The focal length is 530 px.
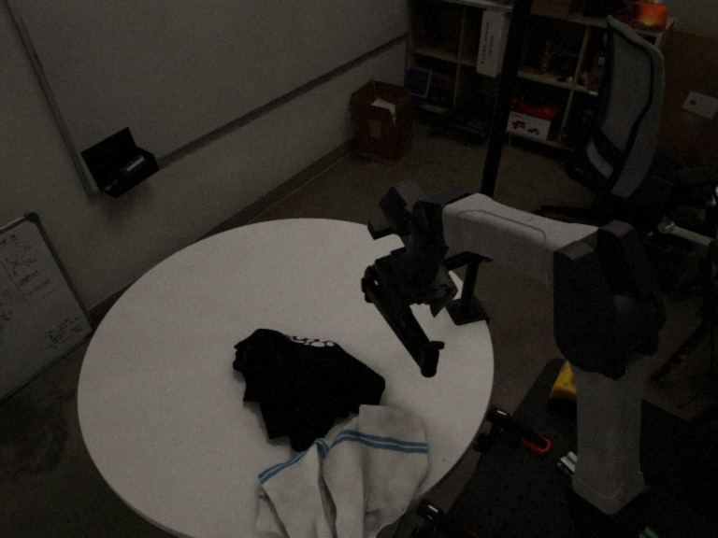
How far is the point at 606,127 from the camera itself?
7.379ft

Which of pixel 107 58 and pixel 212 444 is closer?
pixel 212 444

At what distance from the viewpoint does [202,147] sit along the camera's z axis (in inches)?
89.28

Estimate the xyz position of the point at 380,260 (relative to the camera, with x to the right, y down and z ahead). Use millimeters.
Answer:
(35, -14, 855)

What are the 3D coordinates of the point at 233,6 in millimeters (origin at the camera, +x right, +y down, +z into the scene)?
(-497, -1041, 2098)

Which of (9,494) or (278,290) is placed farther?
(9,494)

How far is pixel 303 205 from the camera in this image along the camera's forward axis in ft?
9.24

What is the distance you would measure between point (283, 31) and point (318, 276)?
150.8 cm

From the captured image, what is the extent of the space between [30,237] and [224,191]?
2.865 ft

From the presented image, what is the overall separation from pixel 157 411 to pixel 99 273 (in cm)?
125.1

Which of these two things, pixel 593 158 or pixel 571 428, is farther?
pixel 593 158

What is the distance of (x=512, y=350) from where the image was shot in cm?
206.3

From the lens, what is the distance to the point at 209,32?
6.752 ft

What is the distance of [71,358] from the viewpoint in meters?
2.06

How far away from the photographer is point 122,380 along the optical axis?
110.7cm

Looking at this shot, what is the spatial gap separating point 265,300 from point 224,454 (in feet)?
1.32

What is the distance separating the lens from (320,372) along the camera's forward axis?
103.9 cm
